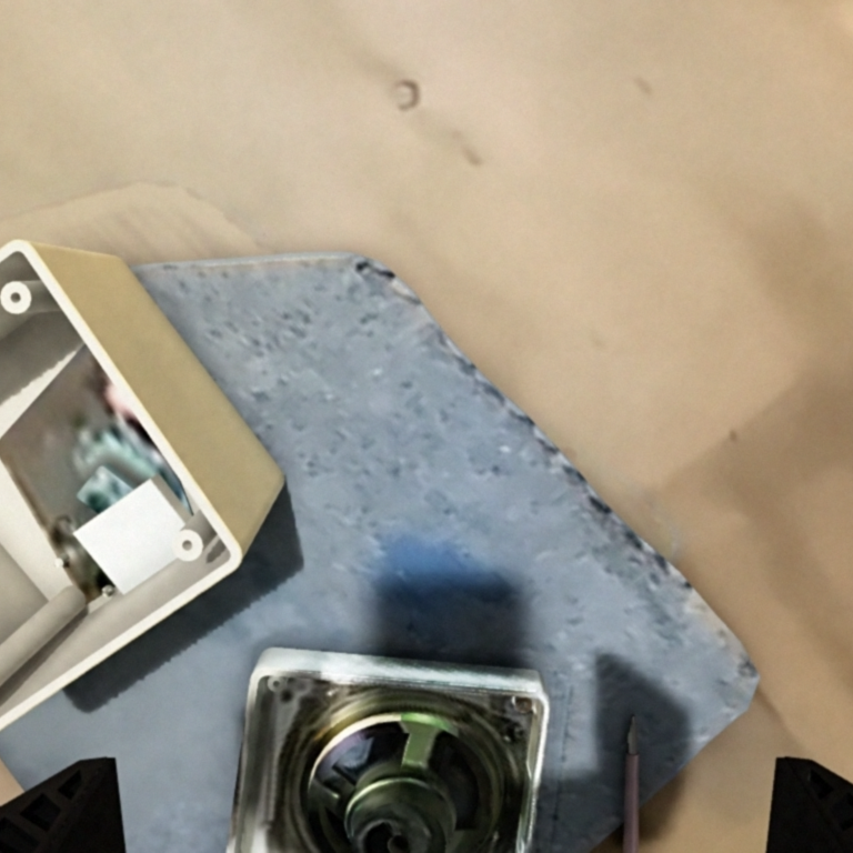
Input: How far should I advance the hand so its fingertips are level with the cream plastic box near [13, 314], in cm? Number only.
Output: 13
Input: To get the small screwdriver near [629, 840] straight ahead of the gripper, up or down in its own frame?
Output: down
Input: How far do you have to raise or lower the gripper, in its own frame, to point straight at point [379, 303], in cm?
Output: 5 up
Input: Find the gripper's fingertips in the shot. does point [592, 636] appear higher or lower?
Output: Higher.
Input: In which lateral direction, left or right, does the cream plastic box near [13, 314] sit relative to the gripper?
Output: left
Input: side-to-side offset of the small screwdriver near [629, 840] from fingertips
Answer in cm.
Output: 6 to the right
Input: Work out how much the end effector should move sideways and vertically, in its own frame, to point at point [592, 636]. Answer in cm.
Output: 5 to the right, 6 down
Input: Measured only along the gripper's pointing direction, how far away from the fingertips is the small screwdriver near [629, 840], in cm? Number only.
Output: 14
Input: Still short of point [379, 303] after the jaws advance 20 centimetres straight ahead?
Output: No.
